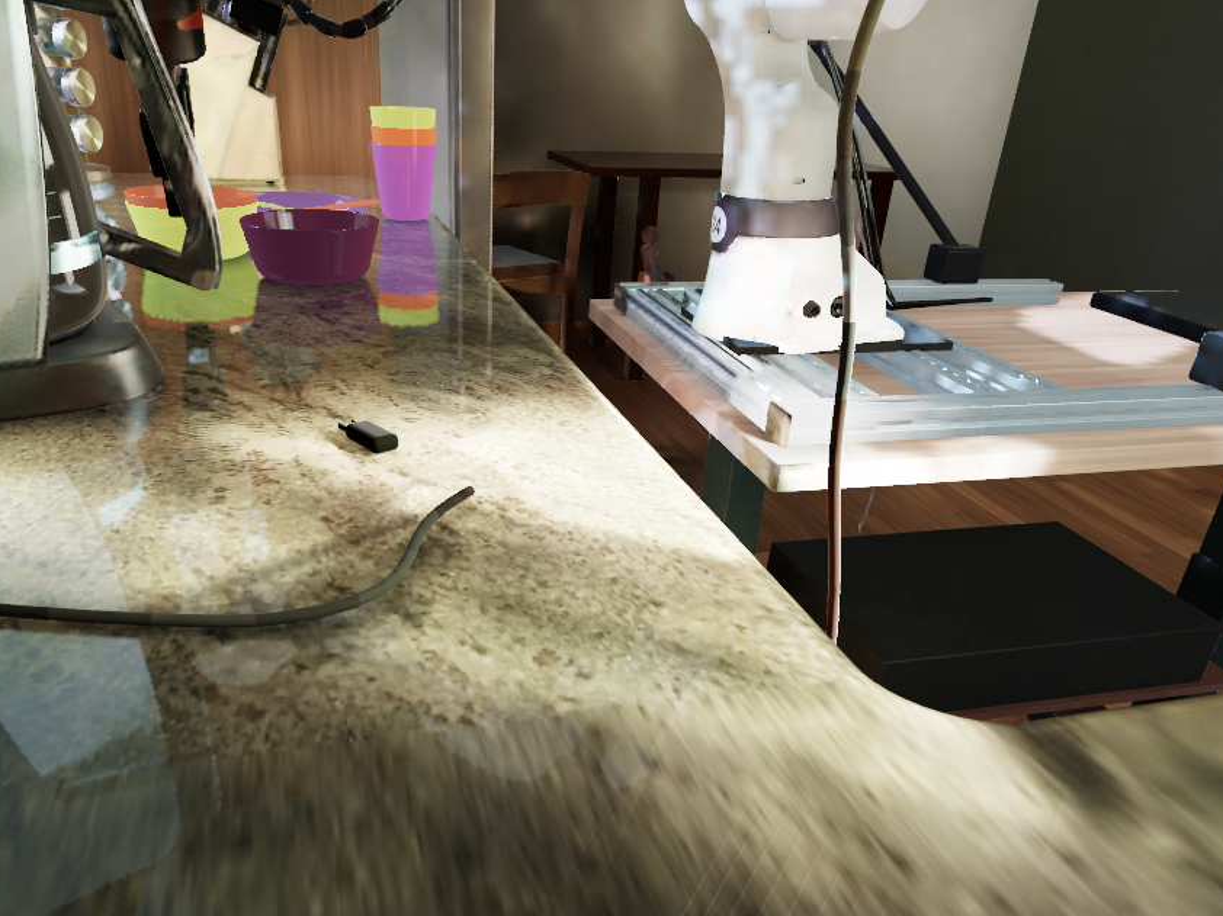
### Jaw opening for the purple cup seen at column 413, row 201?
6.7 centimeters

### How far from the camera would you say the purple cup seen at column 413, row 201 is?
112.8 centimeters

